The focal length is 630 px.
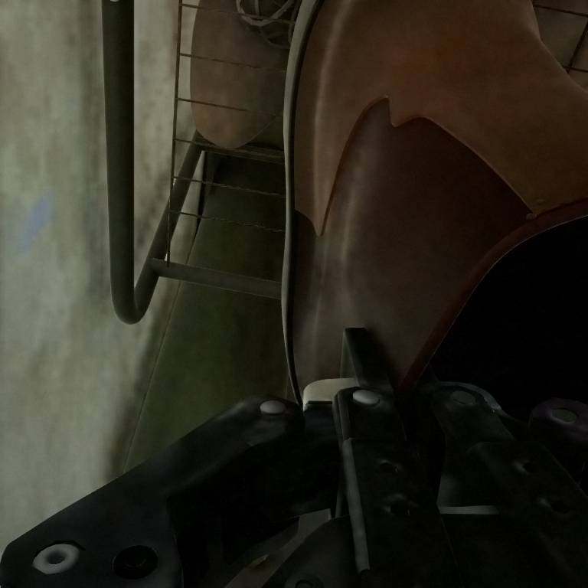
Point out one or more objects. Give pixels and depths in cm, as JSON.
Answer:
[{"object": "shoe rack", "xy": [116, 11], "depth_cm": 26.5}]

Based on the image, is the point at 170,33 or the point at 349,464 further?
the point at 170,33

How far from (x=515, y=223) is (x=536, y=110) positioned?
38 millimetres

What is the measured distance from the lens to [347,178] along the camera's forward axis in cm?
19.1

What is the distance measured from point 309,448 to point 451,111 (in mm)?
82

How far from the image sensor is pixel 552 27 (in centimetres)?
50.6

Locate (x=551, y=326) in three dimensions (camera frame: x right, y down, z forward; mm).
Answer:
(81, 10, 199)

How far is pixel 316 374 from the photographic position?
27.7 centimetres

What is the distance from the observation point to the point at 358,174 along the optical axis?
17.8 cm

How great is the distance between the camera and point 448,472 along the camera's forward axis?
0.387 feet

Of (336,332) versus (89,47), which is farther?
(89,47)

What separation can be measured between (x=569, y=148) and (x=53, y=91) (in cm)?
20.6

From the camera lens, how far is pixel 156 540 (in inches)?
3.34

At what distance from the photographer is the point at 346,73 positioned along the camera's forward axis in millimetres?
185

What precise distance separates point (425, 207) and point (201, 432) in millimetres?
67

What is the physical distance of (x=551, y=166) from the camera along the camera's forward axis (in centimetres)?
11.6

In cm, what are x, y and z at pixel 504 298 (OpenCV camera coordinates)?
(8.7, 0.2, 26.0)

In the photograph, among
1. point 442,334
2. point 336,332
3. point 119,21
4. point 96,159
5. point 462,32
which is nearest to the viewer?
point 442,334
